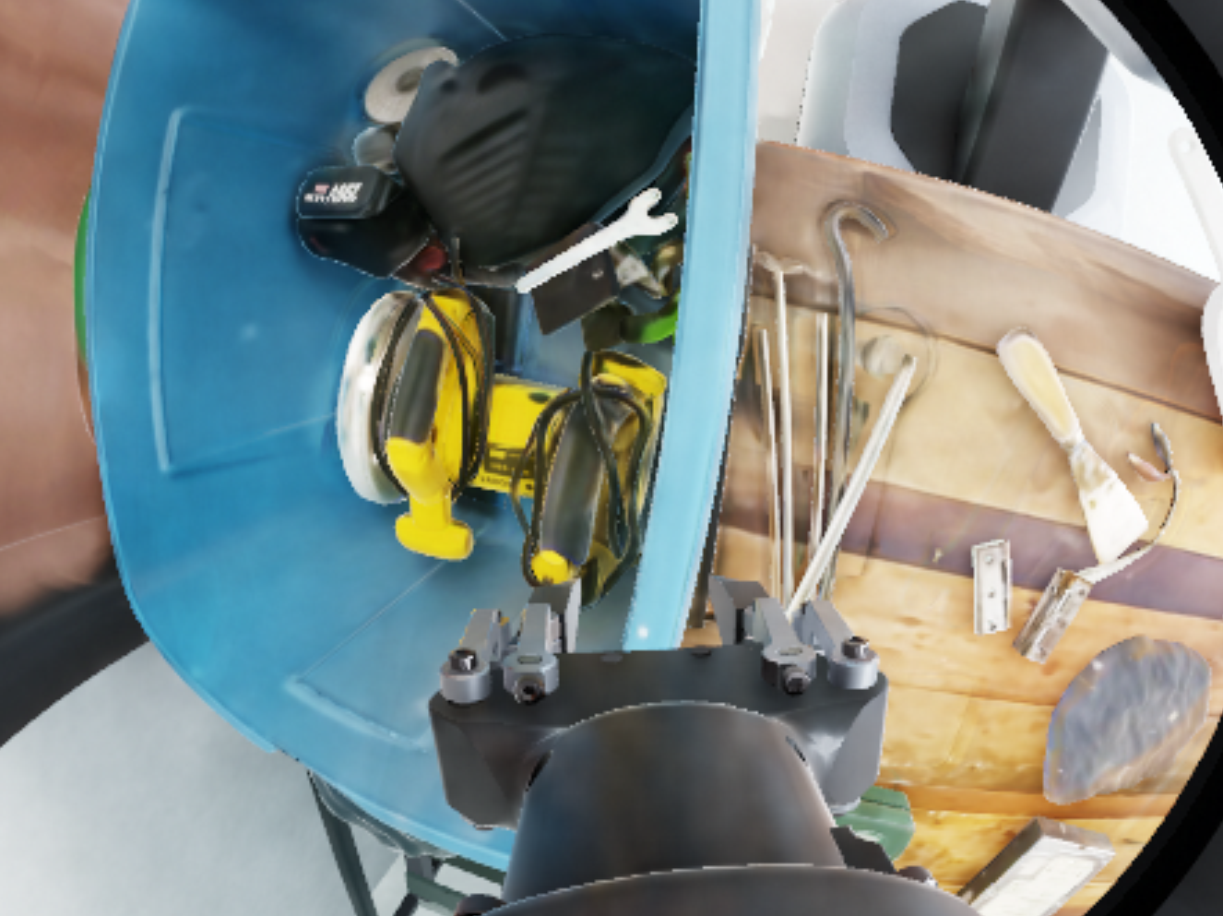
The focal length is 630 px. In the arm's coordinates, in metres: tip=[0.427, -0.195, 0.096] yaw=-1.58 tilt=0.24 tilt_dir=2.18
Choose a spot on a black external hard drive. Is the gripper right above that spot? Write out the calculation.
Black external hard drive: pixel (587, 280)
Going straight down, the gripper lands at: (657, 550)
Error right in the picture ≈ -0.121 m
Error up in the picture ≈ 0.126 m
Picture right, in the arm's axes = (cos(yaw), sin(yaw)) = (cos(-1.58), sin(-1.58)) = (-0.009, -1.000)
Picture up, in the arm's axes = (-sin(yaw), cos(yaw)) = (1.000, -0.009)
Move = error right × picture right + error up × picture up = -0.121 × (-0.009, -1.000) + 0.126 × (1.000, -0.009) = (0.127, 0.120) m
New position = tip + move = (0.427, -0.195) + (0.127, 0.120) = (0.554, -0.075) m
Length of the move = √(0.127² + 0.120²) = 0.175 m
Lined up (within 0.02 m)? 0.175 ≥ 0.02, so no
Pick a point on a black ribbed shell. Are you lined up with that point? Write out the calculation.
Black ribbed shell: pixel (560, 112)
Going straight down, the gripper lands at: (657, 550)
Error right in the picture ≈ -0.118 m
Error up in the picture ≈ 0.269 m
Picture right, in the arm's axes = (cos(yaw), sin(yaw)) = (cos(-1.58), sin(-1.58)) = (-0.009, -1.000)
Picture up, in the arm's axes = (-sin(yaw), cos(yaw)) = (1.000, -0.009)
Move = error right × picture right + error up × picture up = -0.118 × (-0.009, -1.000) + 0.269 × (1.000, -0.009) = (0.270, 0.116) m
New position = tip + move = (0.427, -0.195) + (0.270, 0.116) = (0.697, -0.079) m
Length of the move = √(0.270² + 0.116²) = 0.294 m
Lined up (within 0.02 m)? 0.294 ≥ 0.02, so no
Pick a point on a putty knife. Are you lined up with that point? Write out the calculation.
Putty knife: pixel (1113, 524)
Going straight down, the gripper lands at: (657, 550)
Error right in the picture ≈ 0.287 m
Error up in the picture ≈ -0.027 m, ignoring height (the point only appears above the landing spot because of the viewpoint)
Picture right, in the arm's axes = (cos(yaw), sin(yaw)) = (cos(-1.58), sin(-1.58)) = (-0.009, -1.000)
Picture up, in the arm's axes = (-sin(yaw), cos(yaw)) = (1.000, -0.009)
Move = error right × picture right + error up × picture up = 0.287 × (-0.009, -1.000) + (-0.027) × (1.000, -0.009) = (-0.030, -0.287) m
New position = tip + move = (0.427, -0.195) + (-0.030, -0.287) = (0.397, -0.482) m
Length of the move = √((-0.030)² + (-0.287)²) = 0.289 m
Lined up (within 0.02 m)? 0.289 ≥ 0.02, so no
